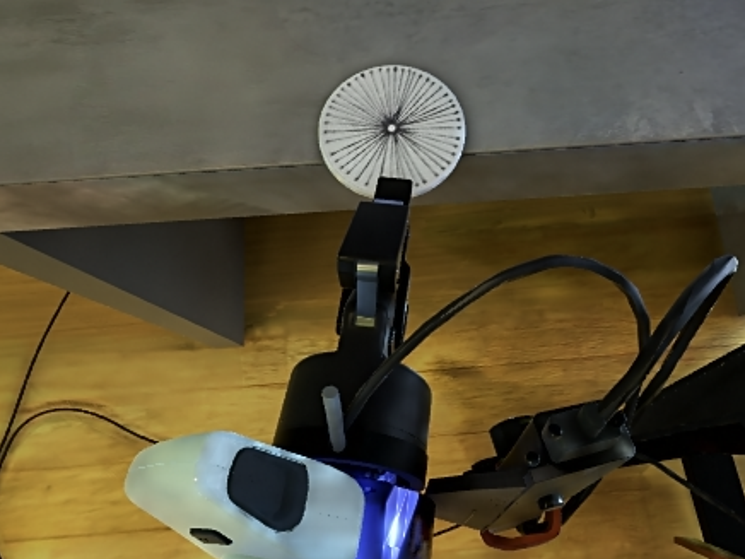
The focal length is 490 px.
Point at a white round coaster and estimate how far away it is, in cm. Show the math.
Pixel: (393, 123)
Edge pixels: (317, 131), (464, 131)
Apparent span = 464 - 317 = 147 px
True span ≈ 10.2 cm
Depth = focal length × true span / apparent span = 490 × 10.2 / 147 = 34.0 cm
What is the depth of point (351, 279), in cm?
22.5
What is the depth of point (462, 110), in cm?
35.7
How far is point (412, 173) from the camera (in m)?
0.337
